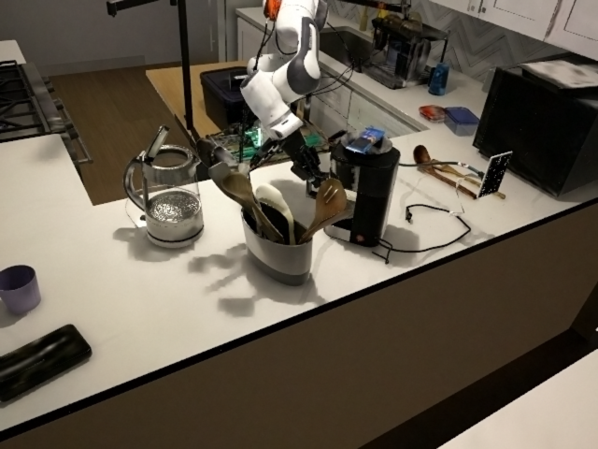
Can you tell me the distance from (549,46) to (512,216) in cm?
105.6

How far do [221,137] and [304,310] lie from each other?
1189 mm

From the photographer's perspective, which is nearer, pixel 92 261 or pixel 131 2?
pixel 92 261

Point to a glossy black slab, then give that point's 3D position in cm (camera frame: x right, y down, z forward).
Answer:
(59, 356), at (-48.5, 26.7, 97.7)

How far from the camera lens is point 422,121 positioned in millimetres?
2059

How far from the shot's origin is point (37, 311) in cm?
109.3

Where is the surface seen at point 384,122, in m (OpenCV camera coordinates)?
(0.399, -0.478, 2.254)

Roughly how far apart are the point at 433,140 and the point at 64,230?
136.2cm

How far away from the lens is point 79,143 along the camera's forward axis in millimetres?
2027

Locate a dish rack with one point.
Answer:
(381,71)

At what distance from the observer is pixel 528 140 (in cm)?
164.2

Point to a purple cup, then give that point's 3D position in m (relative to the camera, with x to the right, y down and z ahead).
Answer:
(18,284), at (-0.651, 0.140, 1.120)

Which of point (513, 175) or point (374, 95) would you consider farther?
point (374, 95)

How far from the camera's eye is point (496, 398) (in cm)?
205.9

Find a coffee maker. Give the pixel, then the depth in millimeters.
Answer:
[374, 213], 1284 millimeters

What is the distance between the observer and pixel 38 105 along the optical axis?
192.8cm

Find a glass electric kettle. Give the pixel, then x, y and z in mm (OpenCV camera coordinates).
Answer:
[172,178], at (-310, -113, 1181)

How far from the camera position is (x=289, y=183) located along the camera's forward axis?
159.3 cm

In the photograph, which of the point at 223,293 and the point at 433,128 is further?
the point at 433,128

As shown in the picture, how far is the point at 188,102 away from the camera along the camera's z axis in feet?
7.018

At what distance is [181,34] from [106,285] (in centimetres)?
120.7

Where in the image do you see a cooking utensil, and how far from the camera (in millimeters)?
(336, 216), 1044 millimeters

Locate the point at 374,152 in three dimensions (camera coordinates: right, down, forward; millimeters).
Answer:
(198, -190, 1269)
